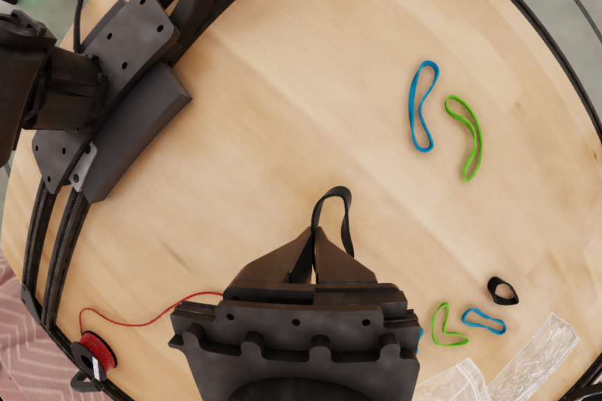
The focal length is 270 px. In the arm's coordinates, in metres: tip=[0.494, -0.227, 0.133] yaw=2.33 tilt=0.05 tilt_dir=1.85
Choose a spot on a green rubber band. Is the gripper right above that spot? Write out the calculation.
Green rubber band: at (468, 163)
Going straight down, the gripper lands at: (316, 217)
Offset right in the picture ≈ 0.128 m
Offset up in the picture ≈ 0.043 m
Picture right, in the arm's axes = (cos(yaw), sin(yaw)) = (cos(2.33), sin(2.33)) = (-0.688, 0.725)
Picture up, in the arm's axes = (-sin(yaw), cos(yaw)) = (-0.725, -0.688)
Move = offset right × picture right + offset up × picture up = 0.128 × (-0.688, 0.725) + 0.043 × (-0.725, -0.688) = (-0.119, 0.063) m
Target = tip + move = (0.494, -0.227) + (-0.119, 0.063) = (0.375, -0.164) m
Distance to move = √((-0.119)² + 0.063²) = 0.135 m
Lined up (within 0.02 m)? 0.135 ≥ 0.02, so no
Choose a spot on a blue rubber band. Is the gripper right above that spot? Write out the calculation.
Blue rubber band: at (423, 64)
Going straight down, the gripper lands at: (316, 217)
Offset right in the picture ≈ 0.087 m
Offset up in the picture ≈ 0.124 m
Picture right, in the arm's axes = (cos(yaw), sin(yaw)) = (cos(2.33), sin(2.33)) = (-0.688, 0.725)
Picture up, in the arm's axes = (-sin(yaw), cos(yaw)) = (-0.725, -0.688)
Move = offset right × picture right + offset up × picture up = 0.087 × (-0.688, 0.725) + 0.124 × (-0.725, -0.688) = (-0.150, -0.022) m
Target = tip + move = (0.494, -0.227) + (-0.150, -0.022) = (0.344, -0.249) m
Distance to move = √((-0.150)² + (-0.022)²) = 0.152 m
Lined up (within 0.02 m)? 0.152 ≥ 0.02, so no
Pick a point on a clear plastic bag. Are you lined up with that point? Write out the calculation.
Clear plastic bag: at (537, 353)
Going straight down, the gripper lands at: (316, 217)
Offset right in the picture ≈ 0.285 m
Offset up in the picture ≈ -0.199 m
Picture right, in the arm's axes = (cos(yaw), sin(yaw)) = (cos(2.33), sin(2.33)) = (-0.688, 0.725)
Picture up, in the arm's axes = (-sin(yaw), cos(yaw)) = (-0.725, -0.688)
Move = offset right × picture right + offset up × picture up = 0.285 × (-0.688, 0.725) + (-0.199) × (-0.725, -0.688) = (-0.052, 0.344) m
Target = tip + move = (0.494, -0.227) + (-0.052, 0.344) = (0.442, 0.117) m
Distance to move = √((-0.052)² + 0.344²) = 0.348 m
Lined up (within 0.02 m)? 0.348 ≥ 0.02, so no
